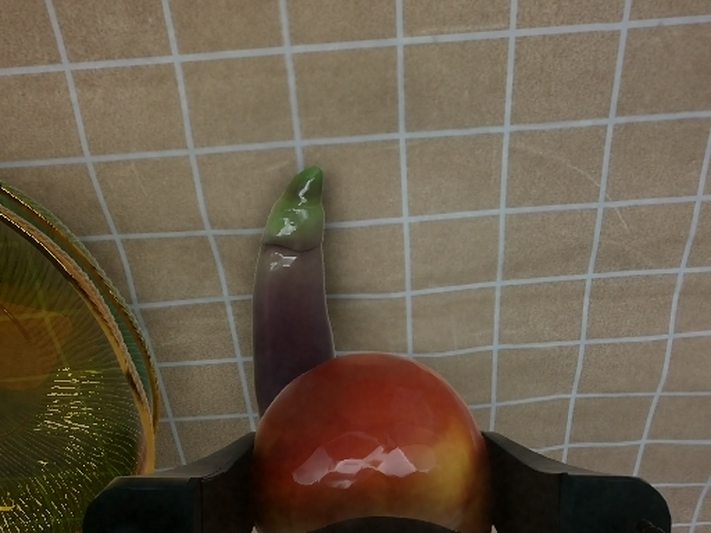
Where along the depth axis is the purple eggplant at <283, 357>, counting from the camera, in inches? roughly 8.4 inches
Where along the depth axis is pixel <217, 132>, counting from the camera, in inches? roughly 8.2 inches
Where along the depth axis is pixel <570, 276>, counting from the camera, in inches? roughly 9.5 inches
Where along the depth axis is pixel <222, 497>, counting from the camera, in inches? roughly 4.7 inches
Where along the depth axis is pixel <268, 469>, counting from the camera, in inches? roughly 5.4 inches
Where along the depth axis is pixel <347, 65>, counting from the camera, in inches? roughly 7.9 inches
